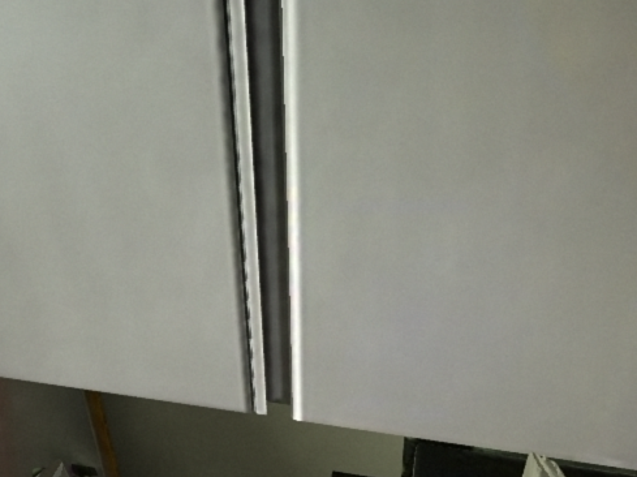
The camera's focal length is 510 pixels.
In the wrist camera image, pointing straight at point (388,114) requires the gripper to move up.
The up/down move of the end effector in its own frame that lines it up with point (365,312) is 8.7 centimetres down.
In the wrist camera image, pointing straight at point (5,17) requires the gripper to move up.
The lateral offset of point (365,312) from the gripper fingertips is 2.3 centimetres right.
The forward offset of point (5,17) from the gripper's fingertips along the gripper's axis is 24.8 centimetres.
